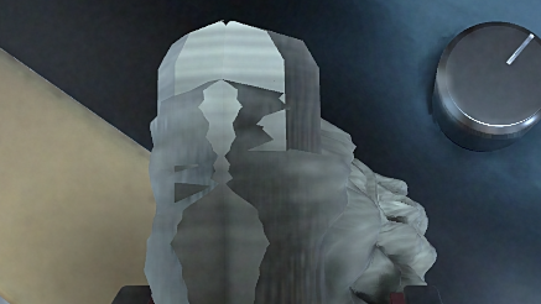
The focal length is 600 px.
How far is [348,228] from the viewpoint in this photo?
0.093 metres

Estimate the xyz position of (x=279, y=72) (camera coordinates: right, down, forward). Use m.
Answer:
(0.001, -0.009, 0.072)

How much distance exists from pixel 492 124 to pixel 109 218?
0.497 ft

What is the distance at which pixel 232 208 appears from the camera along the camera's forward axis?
0.226ft

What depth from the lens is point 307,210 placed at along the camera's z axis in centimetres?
6.9

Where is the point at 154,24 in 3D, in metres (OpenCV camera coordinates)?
(-0.046, -0.052, 0.254)

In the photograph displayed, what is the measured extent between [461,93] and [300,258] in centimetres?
13.6

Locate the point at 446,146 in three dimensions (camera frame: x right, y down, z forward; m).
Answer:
(0.066, -0.002, 0.220)

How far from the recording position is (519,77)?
0.186 m

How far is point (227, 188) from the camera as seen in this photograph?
0.068 meters

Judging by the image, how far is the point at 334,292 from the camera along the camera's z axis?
0.090m

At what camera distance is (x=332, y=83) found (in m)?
0.234

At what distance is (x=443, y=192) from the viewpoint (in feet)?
0.710

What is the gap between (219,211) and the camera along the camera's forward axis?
2.73 inches
